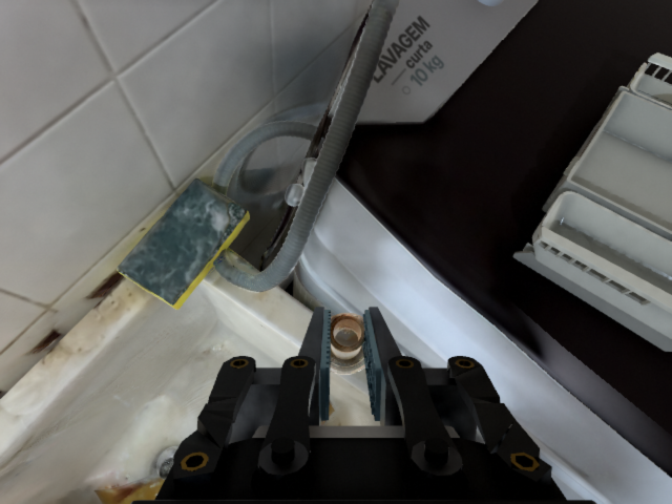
Input: Pixel (364, 53) is how far from pixel (196, 206), in centimetres? Answer in a sentence.
Output: The direct distance between pixel (196, 206) and pixel (364, 53) works out to 22.7 centimeters.
Input: Work out which of the grey drain hose at (338, 139) and pixel (8, 463) is closer to the camera. Answer in a sentence.
Output: From the camera's viewpoint, the closer of the grey drain hose at (338, 139) and pixel (8, 463) is the grey drain hose at (338, 139).
Input: How far is pixel (542, 42) from where the picture was taken, in centimetres? Answer in a sentence.
Output: From where the picture was taken, pixel (542, 42) is about 38.8 centimeters away.
Input: farther from camera: pixel (500, 297) or pixel (196, 206)? Answer in a sentence.
Output: Between pixel (500, 297) and pixel (196, 206), the object deeper in the scene is pixel (196, 206).
Input: Please determine how far apart pixel (203, 208) and the grey drain hose at (338, 139) are. (Unit: centimetres) Answer in a sentence.
Output: Taking depth into account, pixel (203, 208) and the grey drain hose at (338, 139) are 18.7 centimeters apart.
Input: Does the camera see pixel (479, 344) at a greater distance than pixel (203, 208)?
Output: no
